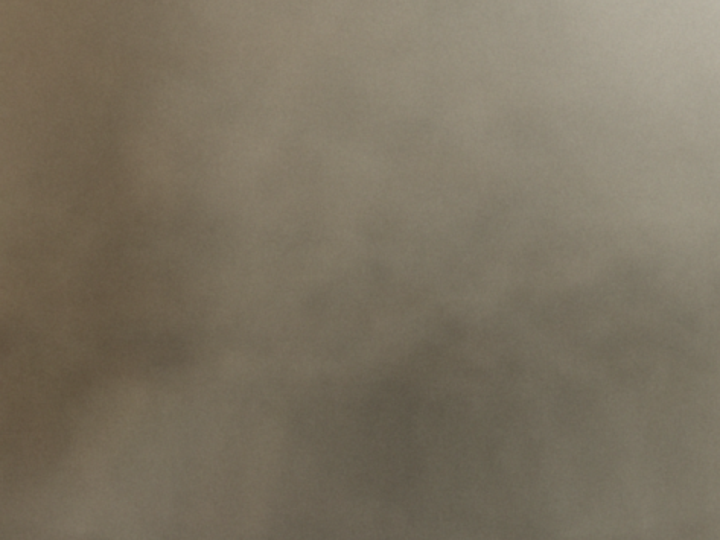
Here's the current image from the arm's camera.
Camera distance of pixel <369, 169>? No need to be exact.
4 centimeters.

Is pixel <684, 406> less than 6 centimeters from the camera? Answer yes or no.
Yes.

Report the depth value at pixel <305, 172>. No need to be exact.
4 centimeters.

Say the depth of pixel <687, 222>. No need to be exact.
4 centimeters.

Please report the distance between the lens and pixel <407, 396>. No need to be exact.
4 centimeters.

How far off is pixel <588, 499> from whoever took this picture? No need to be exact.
4 centimeters.

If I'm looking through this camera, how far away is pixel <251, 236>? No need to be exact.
4 centimeters.

